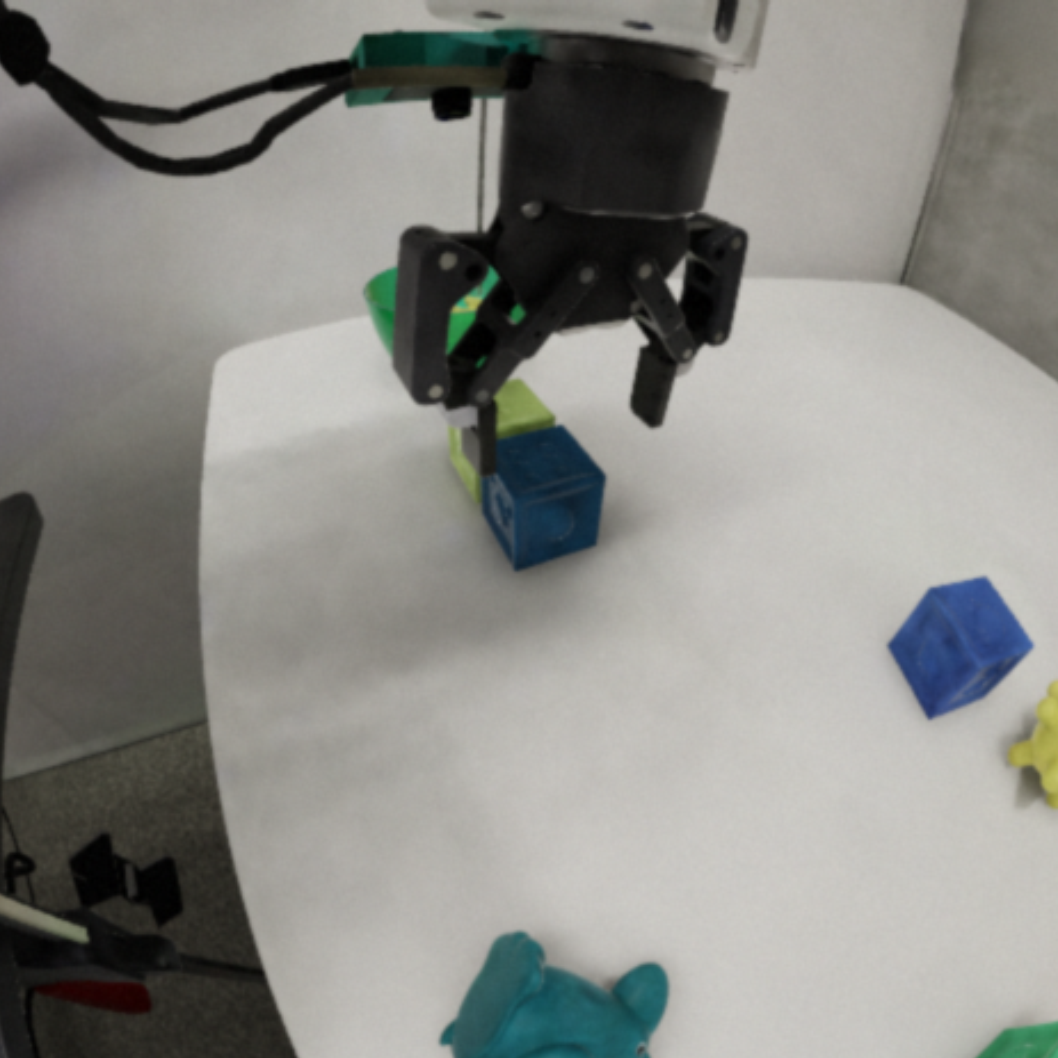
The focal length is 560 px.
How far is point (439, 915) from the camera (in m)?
0.185
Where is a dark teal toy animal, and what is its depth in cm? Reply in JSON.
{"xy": [529, 1040], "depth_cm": 12.0}
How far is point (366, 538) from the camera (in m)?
0.324
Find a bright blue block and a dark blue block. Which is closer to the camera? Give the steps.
Bright blue block: pixel (958, 668), depth: about 24.7 cm
Dark blue block: pixel (538, 471), depth: about 30.0 cm
Compare the depths: 24.7 < 30.0
Closer to the camera: bright blue block
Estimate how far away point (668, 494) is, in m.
0.380
